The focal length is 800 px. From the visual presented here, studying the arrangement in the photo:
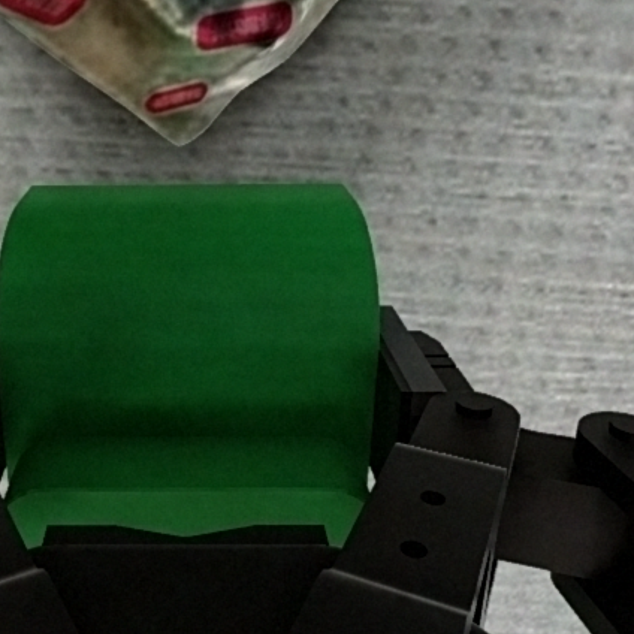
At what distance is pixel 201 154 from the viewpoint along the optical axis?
0.697 ft

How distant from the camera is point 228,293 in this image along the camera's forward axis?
129 millimetres

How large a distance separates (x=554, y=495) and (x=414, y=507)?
3.3cm

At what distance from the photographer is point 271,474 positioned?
0.127 meters

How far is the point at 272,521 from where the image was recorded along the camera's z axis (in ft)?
0.412

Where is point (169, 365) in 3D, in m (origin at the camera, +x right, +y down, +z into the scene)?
(-0.025, 0.008, 0.129)

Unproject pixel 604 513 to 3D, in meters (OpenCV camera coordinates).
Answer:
(0.035, 0.025, 0.110)

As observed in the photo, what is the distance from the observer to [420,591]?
0.073 m

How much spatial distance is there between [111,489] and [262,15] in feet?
0.364

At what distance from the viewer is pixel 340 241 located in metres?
0.137

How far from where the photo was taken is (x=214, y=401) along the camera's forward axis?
133 mm

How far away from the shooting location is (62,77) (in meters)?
0.199

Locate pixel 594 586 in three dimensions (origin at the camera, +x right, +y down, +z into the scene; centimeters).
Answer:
(3.5, 3.5, 11.4)

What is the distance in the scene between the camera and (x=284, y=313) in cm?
13.0

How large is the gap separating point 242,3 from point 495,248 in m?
0.102
